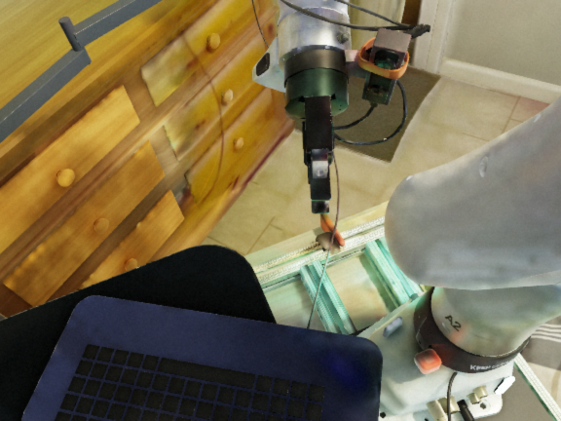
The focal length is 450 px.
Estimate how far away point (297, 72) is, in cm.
51.0
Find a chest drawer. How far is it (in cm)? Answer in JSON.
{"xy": [56, 269], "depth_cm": 117.1}
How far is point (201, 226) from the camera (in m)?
1.68
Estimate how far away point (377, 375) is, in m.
0.48
